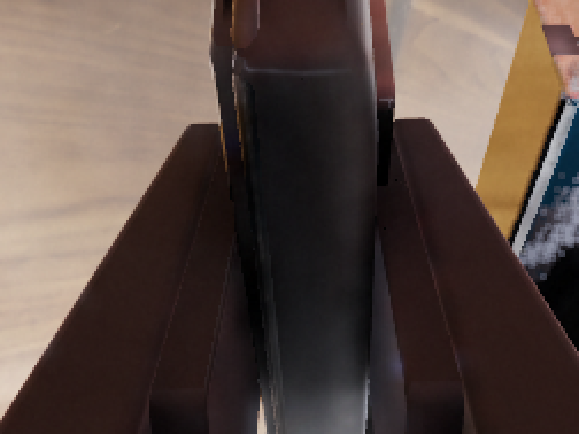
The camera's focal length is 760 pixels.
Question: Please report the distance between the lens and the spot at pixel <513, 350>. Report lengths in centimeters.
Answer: 4.1

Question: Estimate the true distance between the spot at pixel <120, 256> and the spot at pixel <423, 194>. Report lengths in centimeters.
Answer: 2.4

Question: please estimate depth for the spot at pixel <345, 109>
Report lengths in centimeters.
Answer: 4.5

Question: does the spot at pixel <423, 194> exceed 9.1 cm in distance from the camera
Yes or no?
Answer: no

